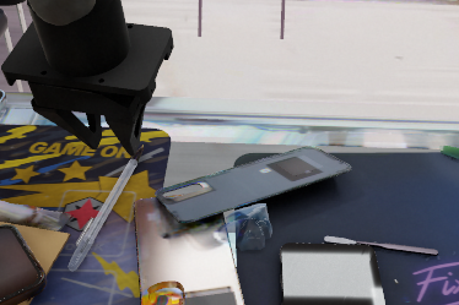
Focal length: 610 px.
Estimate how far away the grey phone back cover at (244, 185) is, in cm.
55.1
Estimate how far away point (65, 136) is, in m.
0.590
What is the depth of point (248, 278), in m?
0.461
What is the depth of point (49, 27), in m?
0.373
